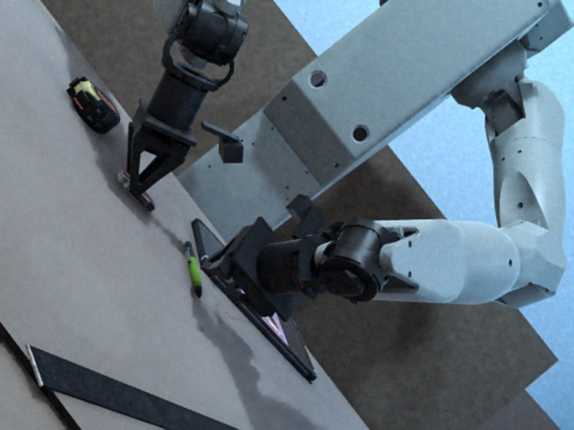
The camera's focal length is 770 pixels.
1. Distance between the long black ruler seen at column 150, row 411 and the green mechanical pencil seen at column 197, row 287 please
34.4 centimetres
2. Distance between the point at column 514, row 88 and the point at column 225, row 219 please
57.5 centimetres
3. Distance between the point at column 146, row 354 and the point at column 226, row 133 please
38.7 centimetres
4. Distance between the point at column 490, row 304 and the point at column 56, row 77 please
133.0 centimetres
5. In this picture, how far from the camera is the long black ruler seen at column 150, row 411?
57.2 centimetres
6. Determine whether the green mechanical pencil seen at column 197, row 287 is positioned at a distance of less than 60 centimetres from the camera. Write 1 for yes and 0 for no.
0
